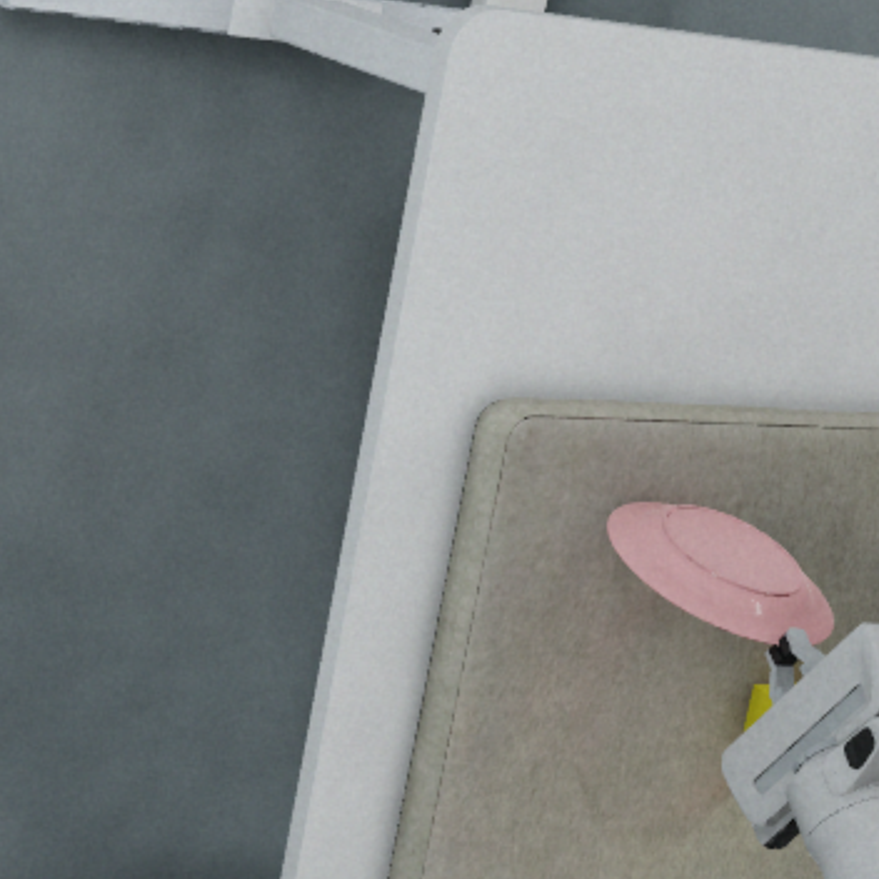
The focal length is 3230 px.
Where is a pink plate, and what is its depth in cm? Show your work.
Pixel: (692, 573)
Edges: (611, 514), (833, 626)
Size in the image = sqrt((833 - 611)^2 + (626 - 514)^2) = 249 px
Physical size ≈ 19.9 cm
Depth = focal length * physical size / size in the image = 3230 * 19.9 / 249 = 258.1 cm
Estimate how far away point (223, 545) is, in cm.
335.1
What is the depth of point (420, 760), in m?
2.62
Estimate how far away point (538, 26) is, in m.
2.50
